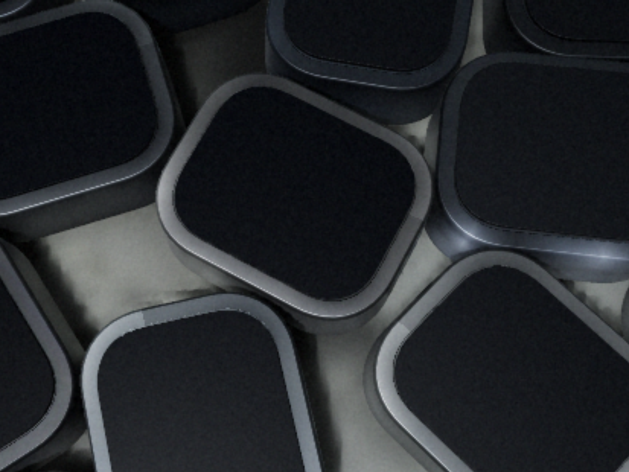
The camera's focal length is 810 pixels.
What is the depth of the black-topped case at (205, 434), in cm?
18.2
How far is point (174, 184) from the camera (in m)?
0.194
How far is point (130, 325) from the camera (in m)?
0.187
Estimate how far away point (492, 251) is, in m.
0.188
